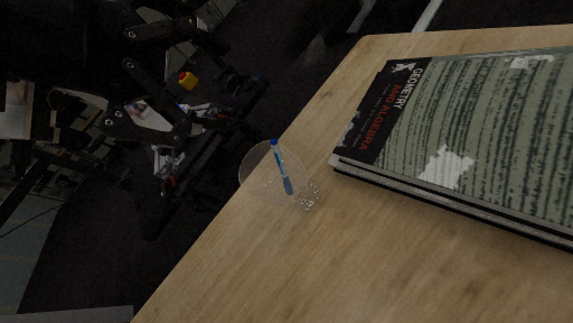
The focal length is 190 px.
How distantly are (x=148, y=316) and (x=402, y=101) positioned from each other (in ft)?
2.199

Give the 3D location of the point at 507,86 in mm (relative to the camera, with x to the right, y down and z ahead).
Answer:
(247, -83, 208)

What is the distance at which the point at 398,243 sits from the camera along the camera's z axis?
0.243 meters

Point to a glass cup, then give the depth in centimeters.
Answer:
[287,178], 24.1 centimeters

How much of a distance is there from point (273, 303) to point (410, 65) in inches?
16.86

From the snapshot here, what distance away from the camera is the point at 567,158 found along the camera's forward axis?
16.0 cm

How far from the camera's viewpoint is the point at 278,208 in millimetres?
373

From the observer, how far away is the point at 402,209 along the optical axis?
25.9cm

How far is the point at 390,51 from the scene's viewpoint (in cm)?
41.0

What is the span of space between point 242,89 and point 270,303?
0.596 m

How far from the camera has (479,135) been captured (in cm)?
20.1

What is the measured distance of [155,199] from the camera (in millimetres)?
594

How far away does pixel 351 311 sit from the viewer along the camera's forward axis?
0.237 meters

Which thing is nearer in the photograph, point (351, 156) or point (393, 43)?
point (351, 156)

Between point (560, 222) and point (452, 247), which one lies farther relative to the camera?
point (452, 247)

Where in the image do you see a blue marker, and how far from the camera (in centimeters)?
(279, 157), 25.2 centimeters

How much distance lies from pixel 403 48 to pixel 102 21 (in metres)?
0.479

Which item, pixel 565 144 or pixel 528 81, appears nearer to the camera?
pixel 565 144

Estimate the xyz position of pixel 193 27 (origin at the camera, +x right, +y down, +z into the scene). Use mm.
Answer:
(-94, -135, 188)
